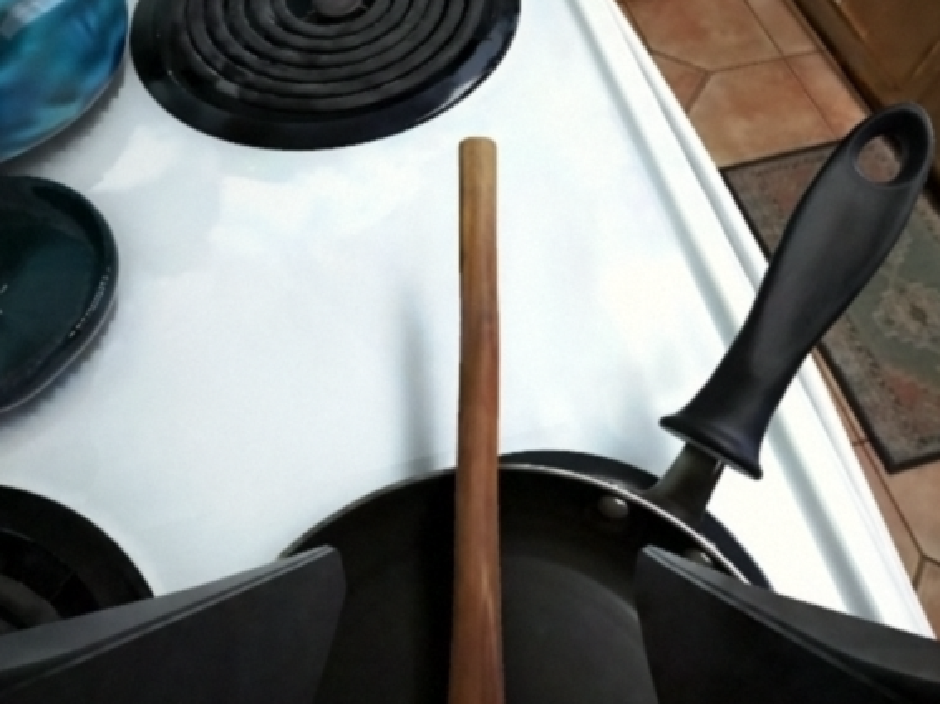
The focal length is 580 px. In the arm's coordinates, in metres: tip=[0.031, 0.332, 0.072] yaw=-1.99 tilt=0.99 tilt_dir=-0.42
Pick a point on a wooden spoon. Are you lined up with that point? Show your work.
Wooden spoon: pixel (484, 693)
Spot straight below the gripper: (503, 594)
Gap right in the image ≈ -0.004 m
Gap up in the image ≈ -0.029 m
Image right, in the arm's axes = (cos(yaw), sin(yaw)) = (cos(-1.99), sin(-1.99)) = (-0.407, -0.913)
Image up, in the arm's axes = (-sin(yaw), cos(yaw)) = (0.913, -0.407)
Move = gap right * image right + gap up * image up = -0.004 * (-0.407, -0.913) + (-0.029) * (0.913, -0.407) = (-0.025, 0.015) m
Target = tip + move = (0.031, 0.332) + (-0.025, 0.015) = (0.006, 0.347) m
Length of the move = sqrt((-0.025)^2 + 0.015^2) = 0.029 m
Lined up (within 0.02 m)? 0.029 >= 0.02, so no
